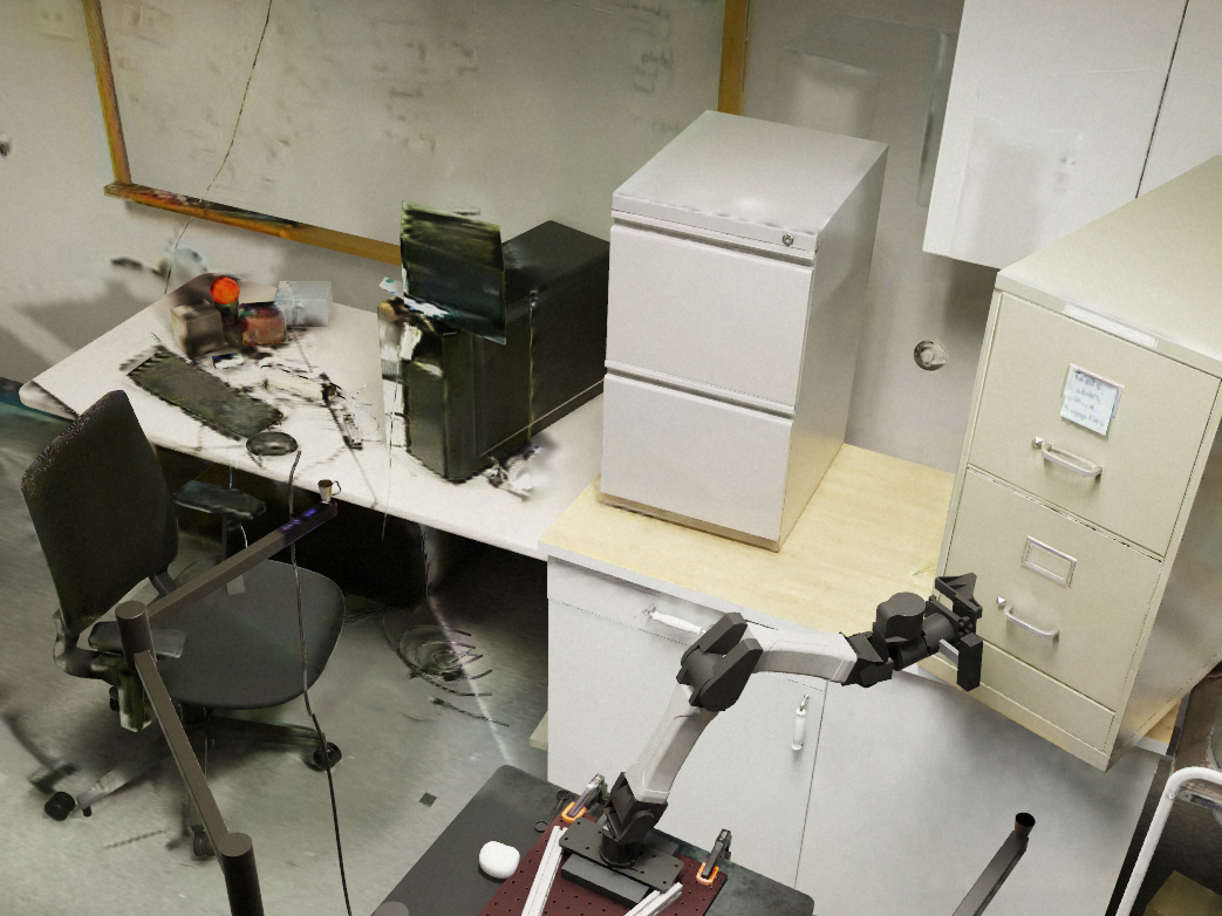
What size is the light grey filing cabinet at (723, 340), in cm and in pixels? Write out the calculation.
True span ≈ 80.8 cm
Edge pixels: (695, 530), (758, 119)
Apparent span = √((758 − 695)² + (530 − 119)²) = 416 px
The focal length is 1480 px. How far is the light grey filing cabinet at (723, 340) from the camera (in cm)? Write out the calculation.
Distance = focal length × true span / apparent span = 1480 × 80.8 / 416 = 287.5 cm
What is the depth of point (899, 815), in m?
2.92
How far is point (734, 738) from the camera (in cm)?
301.7
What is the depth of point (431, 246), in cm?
311.8
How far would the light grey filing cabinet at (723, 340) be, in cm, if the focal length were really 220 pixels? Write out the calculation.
Distance = focal length × true span / apparent span = 220 × 80.8 / 416 = 42.7 cm
